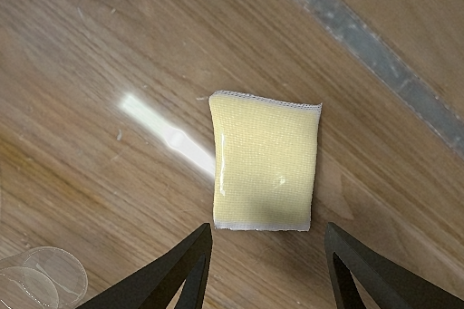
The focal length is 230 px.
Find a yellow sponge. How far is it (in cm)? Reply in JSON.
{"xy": [249, 182], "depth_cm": 15.9}
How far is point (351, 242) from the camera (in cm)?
8.9
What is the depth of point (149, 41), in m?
0.162
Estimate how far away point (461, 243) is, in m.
0.192
